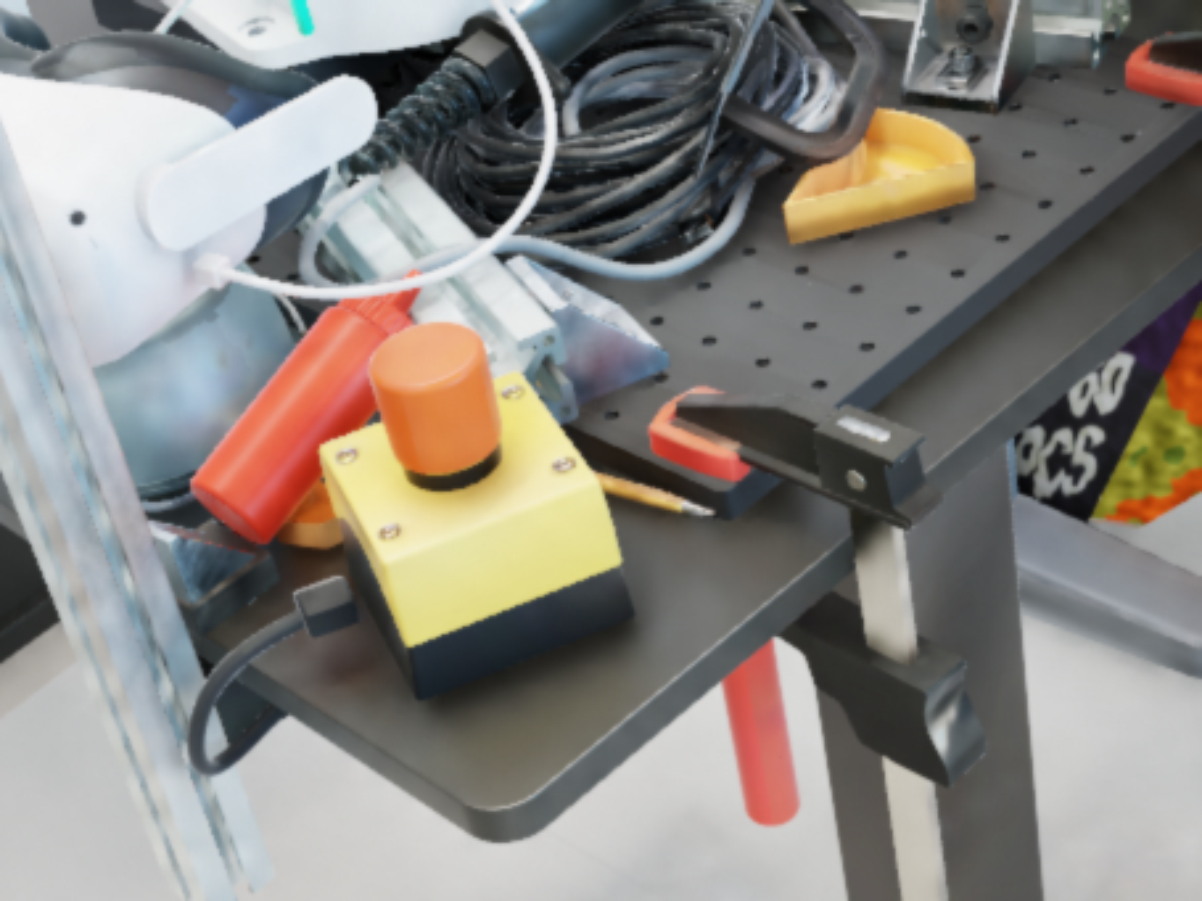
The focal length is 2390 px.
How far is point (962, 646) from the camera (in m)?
0.993
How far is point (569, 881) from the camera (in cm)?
164.7
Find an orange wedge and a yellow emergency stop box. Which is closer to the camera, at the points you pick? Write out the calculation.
Orange wedge: pixel (844, 199), depth ≈ 87.7 cm
Yellow emergency stop box: pixel (458, 566), depth ≈ 73.2 cm
Depths: 73.2 < 87.7
Closer: yellow emergency stop box
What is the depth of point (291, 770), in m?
1.797
